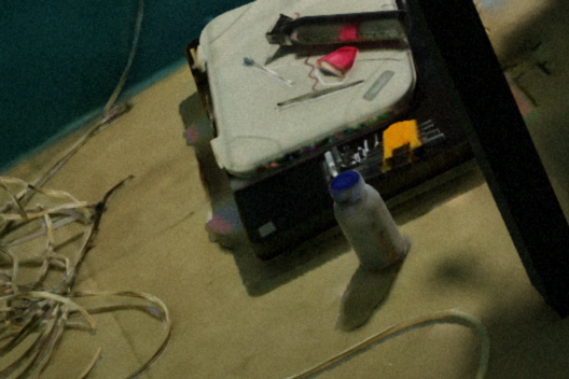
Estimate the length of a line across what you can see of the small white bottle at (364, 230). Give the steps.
Actual size ≈ 4.6 cm
Endpoints: (348, 240), (391, 216)
Size in the image = √((391 - 348)² + (240 - 216)²) = 49 px
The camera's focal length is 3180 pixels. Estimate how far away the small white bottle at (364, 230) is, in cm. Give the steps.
Distance from the camera = focal length × actual size / size in the image = 3180 × 4.6 / 49 = 298.5 cm
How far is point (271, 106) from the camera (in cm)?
308.5
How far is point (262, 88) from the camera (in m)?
3.112
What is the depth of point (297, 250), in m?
3.008
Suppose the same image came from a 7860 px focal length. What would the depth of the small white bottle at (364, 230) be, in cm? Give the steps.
Distance from the camera = focal length × actual size / size in the image = 7860 × 4.6 / 49 = 737.9 cm
